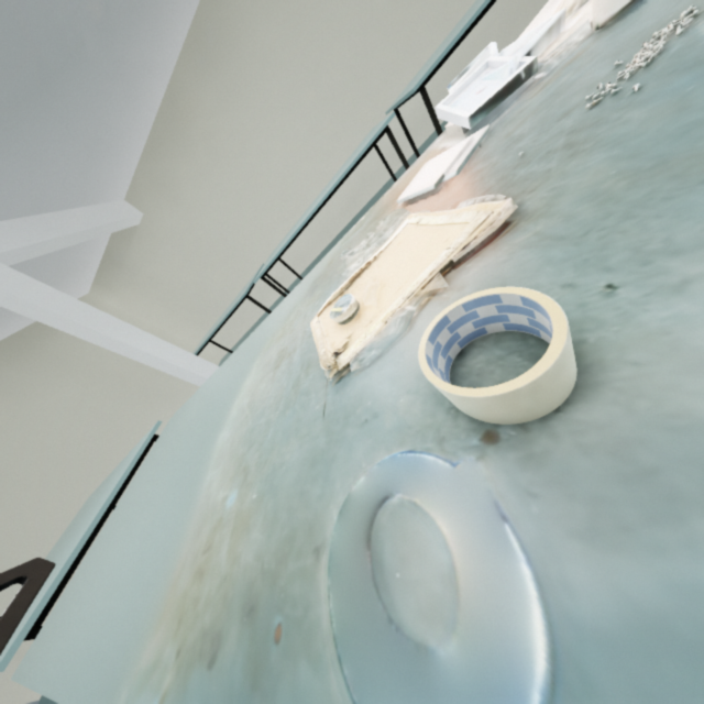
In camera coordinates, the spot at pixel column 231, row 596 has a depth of 231 mm.
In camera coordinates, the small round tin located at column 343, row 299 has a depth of 386 mm.
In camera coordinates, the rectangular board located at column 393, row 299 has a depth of 304 mm.
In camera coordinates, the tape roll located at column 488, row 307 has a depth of 164 mm.
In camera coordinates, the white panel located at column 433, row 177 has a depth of 424 mm.
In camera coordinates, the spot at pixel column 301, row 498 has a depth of 237 mm.
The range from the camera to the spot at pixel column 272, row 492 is 278 mm.
